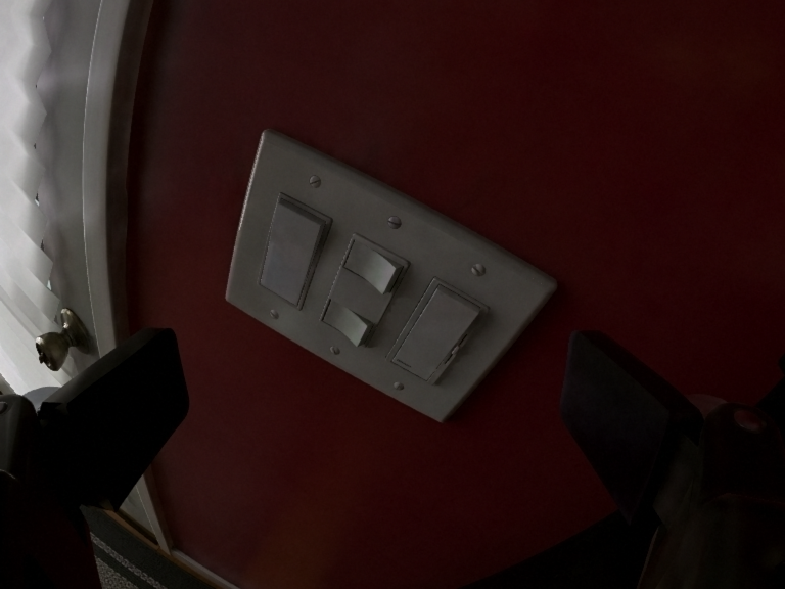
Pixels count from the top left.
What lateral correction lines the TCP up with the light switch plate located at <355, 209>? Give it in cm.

1.4 to the left

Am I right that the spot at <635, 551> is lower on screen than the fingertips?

yes

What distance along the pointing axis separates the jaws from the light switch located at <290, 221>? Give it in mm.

120

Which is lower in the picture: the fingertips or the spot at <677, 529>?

the spot at <677, 529>

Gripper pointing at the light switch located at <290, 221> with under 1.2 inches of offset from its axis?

no

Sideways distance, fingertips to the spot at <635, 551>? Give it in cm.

14.4 to the right

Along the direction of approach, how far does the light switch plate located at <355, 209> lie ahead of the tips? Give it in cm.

11.3

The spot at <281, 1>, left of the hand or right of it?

left

